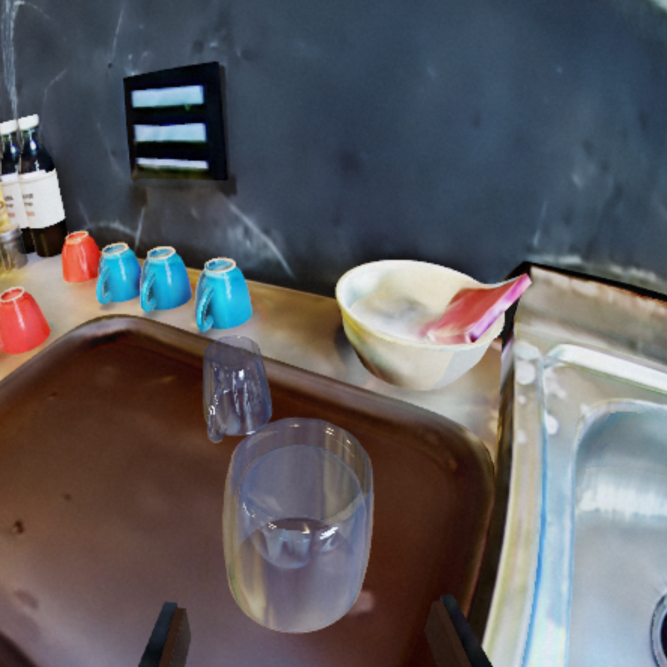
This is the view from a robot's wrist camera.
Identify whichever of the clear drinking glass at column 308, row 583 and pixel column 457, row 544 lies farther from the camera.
pixel column 457, row 544
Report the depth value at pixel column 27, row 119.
44.2 centimeters
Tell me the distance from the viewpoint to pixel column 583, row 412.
33.0 centimeters
